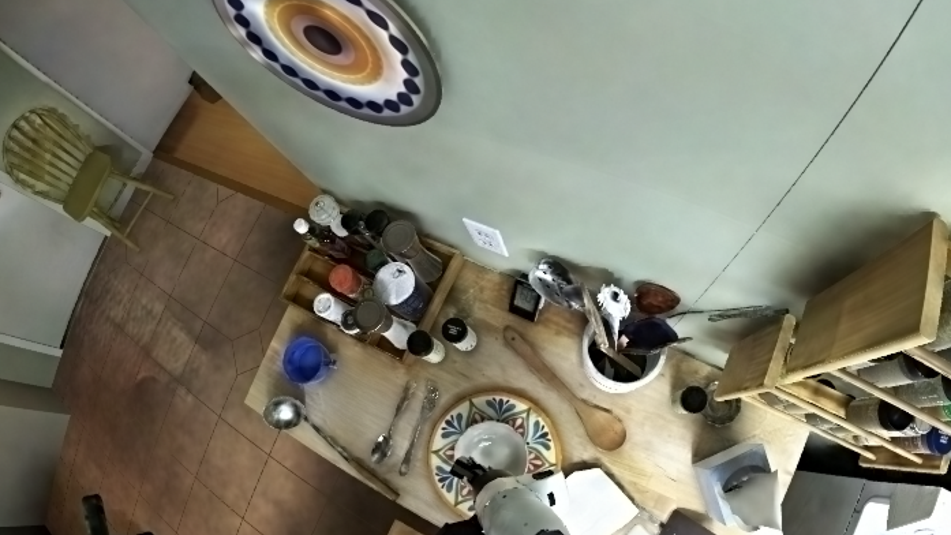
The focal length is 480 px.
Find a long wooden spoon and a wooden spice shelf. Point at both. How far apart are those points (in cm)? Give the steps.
Long wooden spoon: at (605, 427), depth ≈ 91.0 cm
Wooden spice shelf: at (884, 309), depth ≈ 26.9 cm
Offset across the image ≈ 22.8 cm
Depth offset = 91.0 - 26.9 = 64.1 cm
Total distance = sqrt(offset across the image^2 + depth offset^2) = sqrt(22.8^2 + 64.1^2) = 68.0 cm
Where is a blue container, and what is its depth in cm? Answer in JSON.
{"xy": [300, 366], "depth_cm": 105.9}
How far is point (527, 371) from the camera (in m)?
0.968
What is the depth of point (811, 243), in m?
0.360
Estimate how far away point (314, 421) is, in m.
1.027
